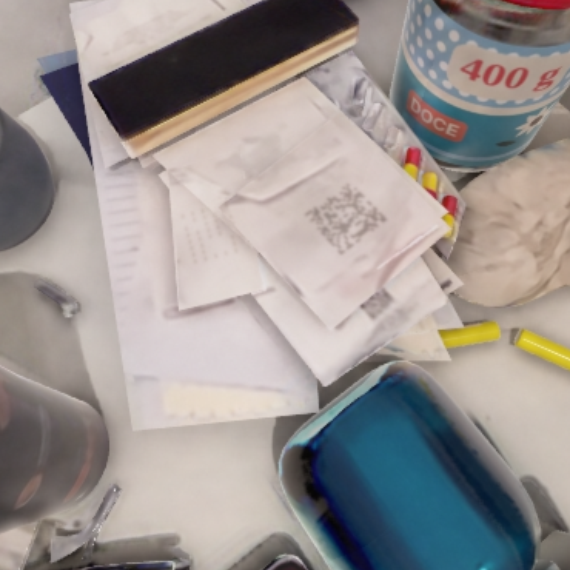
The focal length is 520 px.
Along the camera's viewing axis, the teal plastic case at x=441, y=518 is 201 mm out.
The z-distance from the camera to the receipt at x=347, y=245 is 234 mm.
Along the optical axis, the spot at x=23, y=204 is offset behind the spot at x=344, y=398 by 56 mm.
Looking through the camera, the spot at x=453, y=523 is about 201 mm away.
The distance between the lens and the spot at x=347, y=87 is 289 mm.
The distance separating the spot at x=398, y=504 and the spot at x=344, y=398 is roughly 47 mm.
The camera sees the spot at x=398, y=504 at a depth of 204 mm.
